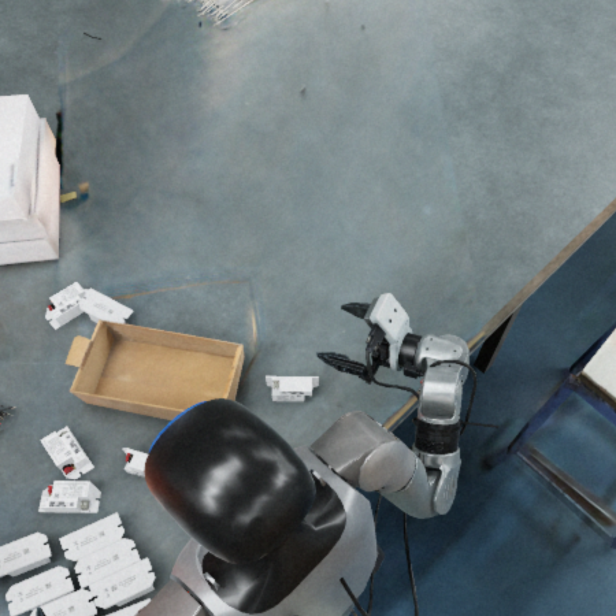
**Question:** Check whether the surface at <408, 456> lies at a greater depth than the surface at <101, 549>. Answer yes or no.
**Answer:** no

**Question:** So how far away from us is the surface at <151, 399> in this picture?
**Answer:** roughly 1116mm

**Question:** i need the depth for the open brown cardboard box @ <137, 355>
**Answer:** roughly 1156mm

